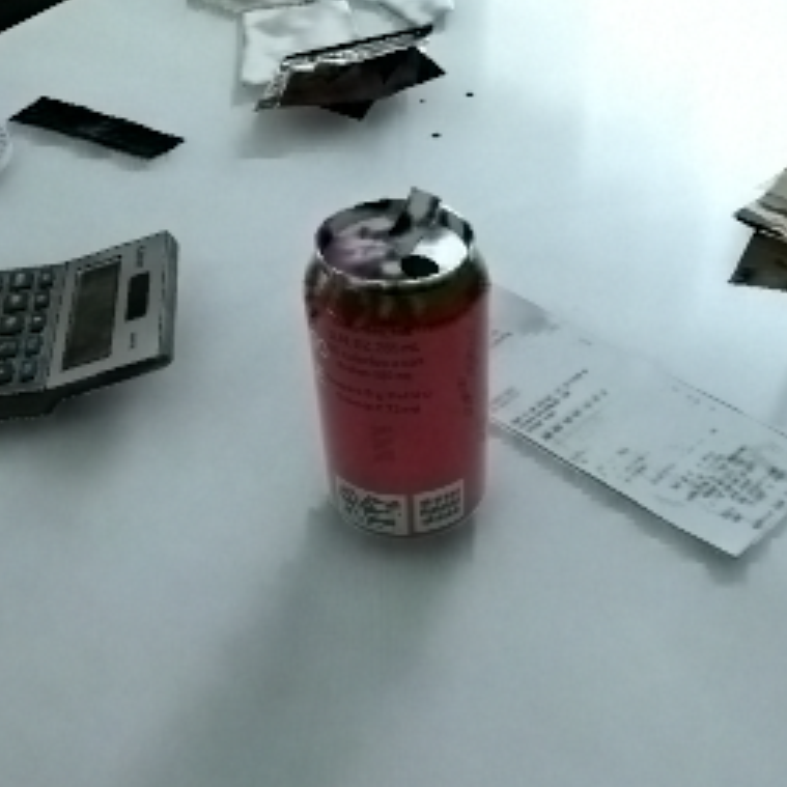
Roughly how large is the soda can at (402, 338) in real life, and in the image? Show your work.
Physical size: about 12.9 cm
Opposite edges: (385, 199), (427, 538)
Size in pixels = sqrt((427 - 385)^2 + (538 - 199)^2) = 342 px
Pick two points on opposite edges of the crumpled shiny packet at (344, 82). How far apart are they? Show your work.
Physical size: about 11.0 cm
Opposite edges: (258, 101), (435, 63)
Size in pixels = sqrt((435 - 258)^2 + (101 - 63)^2) = 181 px
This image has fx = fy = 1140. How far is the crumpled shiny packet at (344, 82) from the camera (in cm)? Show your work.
Distance = focal length * physical size / size in pixels = 1140 * 11.0 / 181 = 69.3 cm
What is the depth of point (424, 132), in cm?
70.7
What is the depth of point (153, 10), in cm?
83.0
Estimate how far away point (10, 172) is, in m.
0.66
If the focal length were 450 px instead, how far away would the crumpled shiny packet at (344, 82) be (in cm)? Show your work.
Distance = focal length * physical size / size in pixels = 450 * 11.0 / 181 = 27.3 cm
